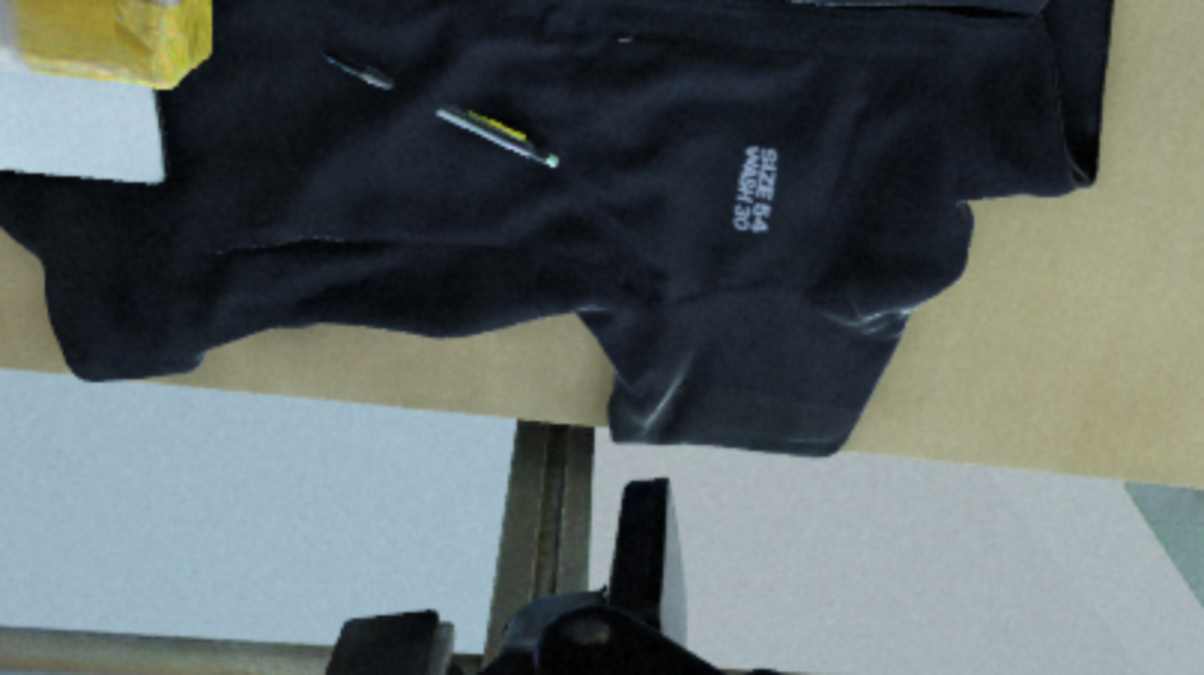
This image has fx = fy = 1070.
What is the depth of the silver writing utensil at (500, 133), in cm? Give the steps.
Physical span ≈ 7.1 cm
Edge pixels: (443, 107), (558, 161)
Span in pixels = √((558 − 443)² + (161 − 107)²) = 127 px
Distance from the camera = focal length × physical span / span in pixels = 1070 × 7.1 / 127 = 59.8 cm
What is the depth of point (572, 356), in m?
0.734
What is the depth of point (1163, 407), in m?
0.801
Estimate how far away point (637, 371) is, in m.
0.694
